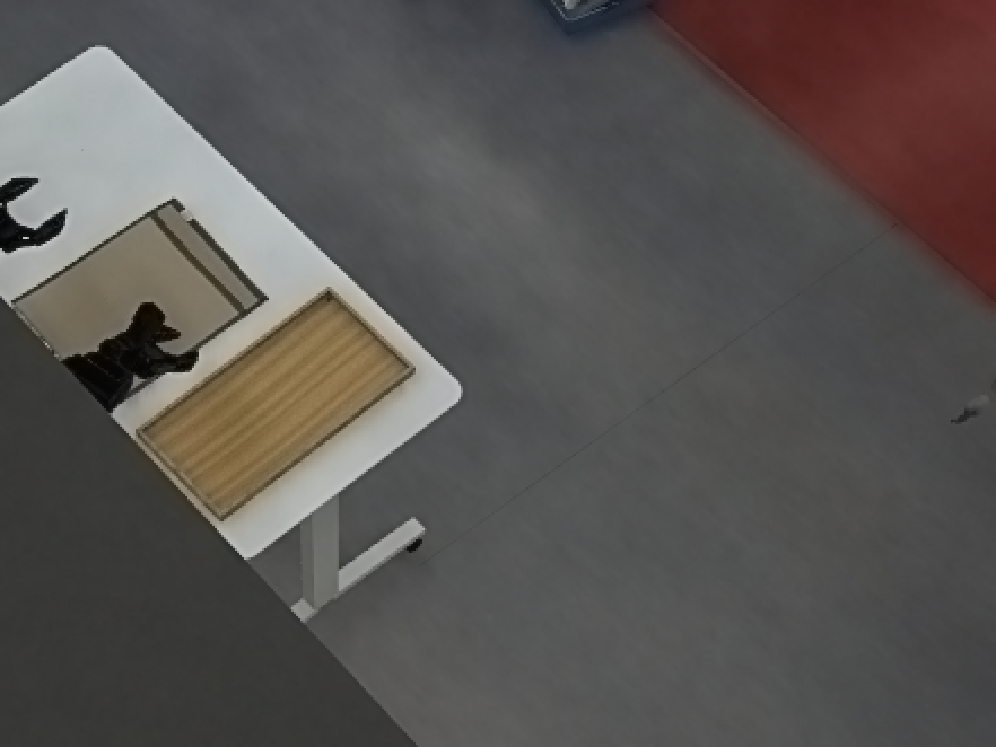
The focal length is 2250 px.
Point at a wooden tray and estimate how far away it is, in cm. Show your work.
Location: (217, 436)
Opposite edges: (182, 471), (365, 331)
Size in the image = √((365 − 182)² + (471 − 331)²) = 230 px
Real size ≈ 48.2 cm
Depth = focal length × real size / size in the image = 2250 × 48.2 / 230 = 471.5 cm
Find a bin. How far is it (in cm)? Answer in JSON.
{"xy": [581, 21], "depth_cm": 593.3}
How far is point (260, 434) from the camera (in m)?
4.454
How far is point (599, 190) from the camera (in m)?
5.719
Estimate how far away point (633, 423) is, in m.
5.376
